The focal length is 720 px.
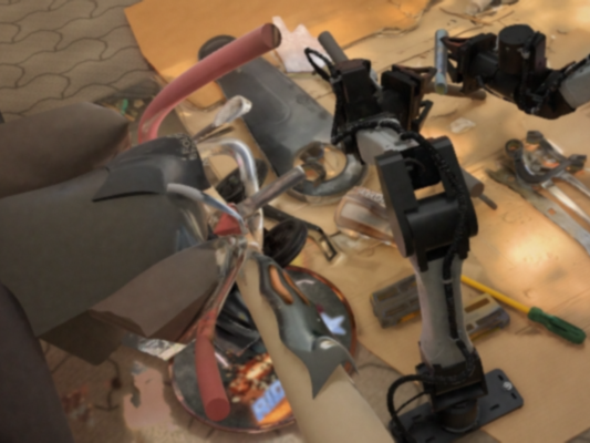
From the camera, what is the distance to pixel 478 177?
140.4cm

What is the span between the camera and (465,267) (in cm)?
126.4

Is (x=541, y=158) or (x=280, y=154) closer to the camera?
(x=541, y=158)

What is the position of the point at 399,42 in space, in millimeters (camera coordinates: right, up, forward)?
(253, 435, 1742)

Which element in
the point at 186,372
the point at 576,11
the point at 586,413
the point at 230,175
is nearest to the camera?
the point at 586,413

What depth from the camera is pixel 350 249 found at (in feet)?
4.365

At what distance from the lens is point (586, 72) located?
1.099m

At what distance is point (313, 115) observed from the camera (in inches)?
62.22

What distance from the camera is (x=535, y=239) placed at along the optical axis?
1.282 metres

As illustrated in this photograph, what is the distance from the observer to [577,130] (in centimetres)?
145.2

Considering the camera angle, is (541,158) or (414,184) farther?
(541,158)

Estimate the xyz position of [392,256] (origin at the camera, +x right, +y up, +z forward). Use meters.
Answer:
(0.178, -0.064, 1.305)

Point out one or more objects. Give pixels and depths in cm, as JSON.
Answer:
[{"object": "dark grey metal tube", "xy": [442, 61], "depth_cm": 126.7}, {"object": "dark grey bicycle pedal", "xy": [386, 306], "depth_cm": 120.6}, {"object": "grey spanner", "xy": [558, 218], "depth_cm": 130.2}]

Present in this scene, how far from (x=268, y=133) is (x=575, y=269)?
0.694 meters

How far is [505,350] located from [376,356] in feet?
0.673

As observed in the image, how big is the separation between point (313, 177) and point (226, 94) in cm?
35.1

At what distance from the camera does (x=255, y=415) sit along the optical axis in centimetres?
111.6

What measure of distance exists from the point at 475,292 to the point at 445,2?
91.3 centimetres
